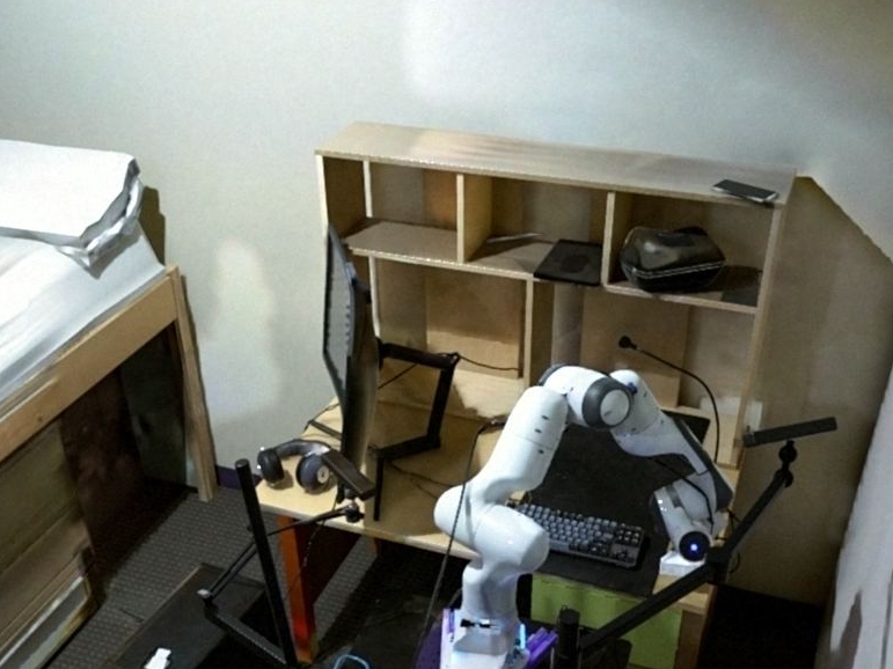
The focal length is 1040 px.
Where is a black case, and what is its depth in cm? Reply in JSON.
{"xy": [692, 248], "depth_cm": 259.1}
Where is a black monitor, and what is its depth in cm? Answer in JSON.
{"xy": [353, 331], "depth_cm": 238.8}
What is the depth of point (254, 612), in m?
2.897
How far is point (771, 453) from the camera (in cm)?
309.7
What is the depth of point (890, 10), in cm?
235.3
